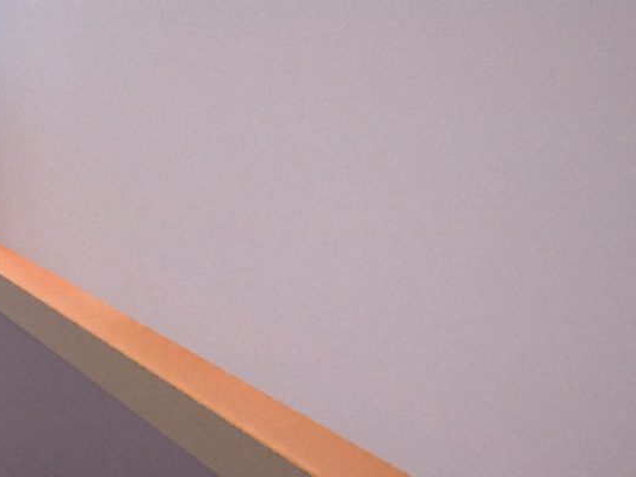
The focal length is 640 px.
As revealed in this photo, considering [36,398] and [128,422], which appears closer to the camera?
[128,422]

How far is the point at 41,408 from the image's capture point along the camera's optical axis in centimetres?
17.6

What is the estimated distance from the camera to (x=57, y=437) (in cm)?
17.0

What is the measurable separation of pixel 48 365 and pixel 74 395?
0.051ft

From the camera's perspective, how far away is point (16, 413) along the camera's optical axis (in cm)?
19.0

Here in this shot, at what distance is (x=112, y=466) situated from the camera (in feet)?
0.486

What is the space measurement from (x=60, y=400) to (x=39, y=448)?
26mm

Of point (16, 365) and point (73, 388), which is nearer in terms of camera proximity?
point (73, 388)

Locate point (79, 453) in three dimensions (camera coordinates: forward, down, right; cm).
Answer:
(16.1, 5.4, -6.1)

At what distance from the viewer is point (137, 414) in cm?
13.6

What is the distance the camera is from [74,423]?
0.161m

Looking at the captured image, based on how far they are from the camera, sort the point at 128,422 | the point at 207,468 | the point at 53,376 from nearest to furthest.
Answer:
the point at 207,468 → the point at 128,422 → the point at 53,376

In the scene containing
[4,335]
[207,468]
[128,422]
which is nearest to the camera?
[207,468]

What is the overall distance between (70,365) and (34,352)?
0.023 meters

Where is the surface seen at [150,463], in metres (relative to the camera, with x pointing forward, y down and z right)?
(0.135, 0.048, -0.036)

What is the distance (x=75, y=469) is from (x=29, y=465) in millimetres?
34

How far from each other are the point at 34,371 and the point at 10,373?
0.020m

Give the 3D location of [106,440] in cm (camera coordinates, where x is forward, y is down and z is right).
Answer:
(14.9, 4.7, -5.0)

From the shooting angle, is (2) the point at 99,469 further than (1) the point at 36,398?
No

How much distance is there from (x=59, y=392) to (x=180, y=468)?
5.6 centimetres

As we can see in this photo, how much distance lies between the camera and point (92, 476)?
0.157 metres

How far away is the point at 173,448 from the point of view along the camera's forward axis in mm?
128

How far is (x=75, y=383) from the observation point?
0.157m
